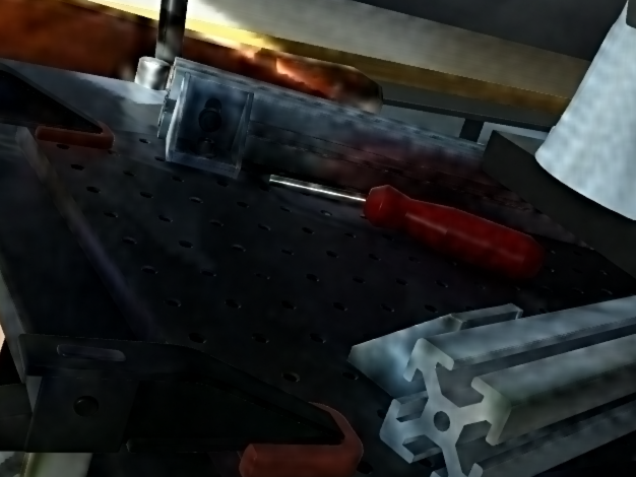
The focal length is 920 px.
1. What's the camera depth reading for the screwdriver at (x=446, y=239)? Report lengths in cm.
about 47.6 cm
2. What's the camera depth reading for the point at (x=360, y=388)? Report lengths in cm.
about 32.9 cm
3. What's the camera depth reading for the point at (x=441, y=127)? Report lengths in cm.
about 206.3 cm
